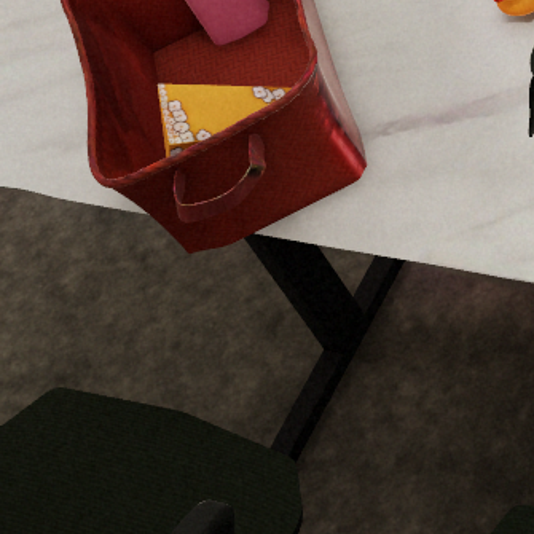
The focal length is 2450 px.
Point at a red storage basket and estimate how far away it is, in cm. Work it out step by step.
Position in the image: (117, 35)
Endpoints: (86, 93), (318, 13)
Apparent size = √((318 - 86)² + (93 - 13)²) = 245 px
True size ≈ 29.4 cm
Distance from the camera = focal length × true size / apparent size = 2450 × 29.4 / 245 = 294.0 cm
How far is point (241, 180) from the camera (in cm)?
255.3
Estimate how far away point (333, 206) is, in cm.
271.0
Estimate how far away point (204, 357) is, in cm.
364.2
